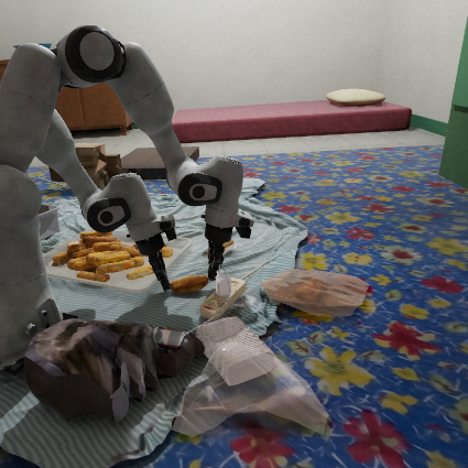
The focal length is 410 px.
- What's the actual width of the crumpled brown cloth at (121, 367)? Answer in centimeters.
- 30.1 cm.
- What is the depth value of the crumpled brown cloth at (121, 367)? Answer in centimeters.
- 75.2 cm.
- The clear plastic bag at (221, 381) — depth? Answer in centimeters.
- 78.1 cm.
